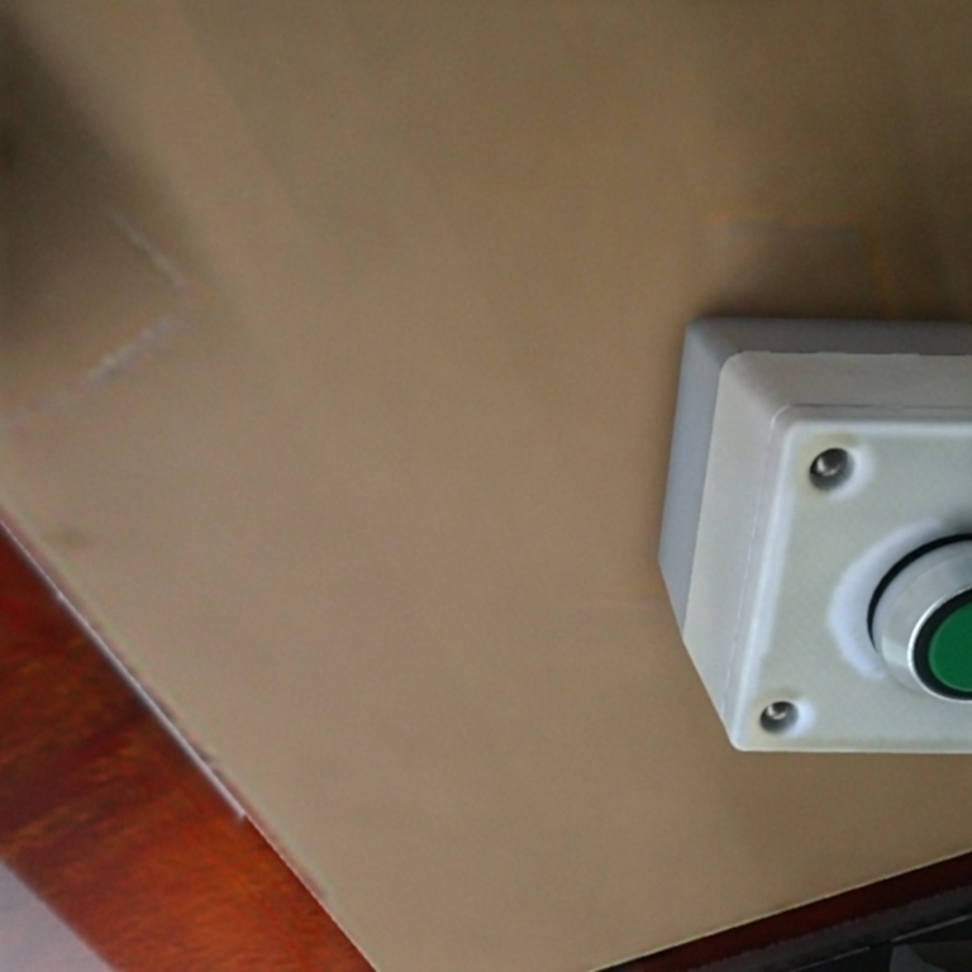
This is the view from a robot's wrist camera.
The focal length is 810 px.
To aim the arm at the spot at pixel <282, 532>, jog it 6 cm to the left and 4 cm up.
The horizontal and vertical correction to target the spot at pixel <477, 371> is 0 cm to the left and 8 cm up.
The Euclidean distance from the gripper fingertips to the spot at pixel <596, 456> is 15 cm.
